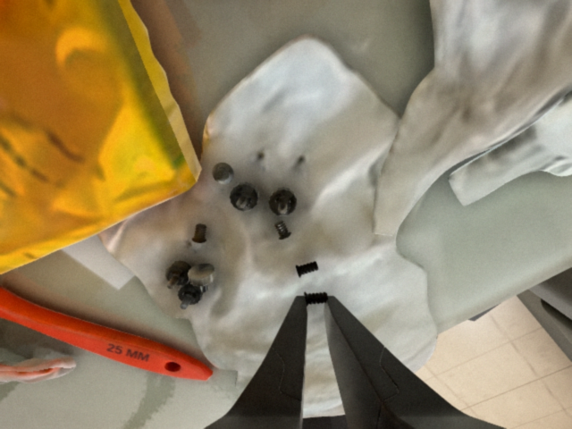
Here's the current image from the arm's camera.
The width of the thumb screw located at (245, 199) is 0.011 meters.
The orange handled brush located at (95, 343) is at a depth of 0.125 meters.
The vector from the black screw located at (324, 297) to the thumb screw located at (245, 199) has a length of 0.054 meters.
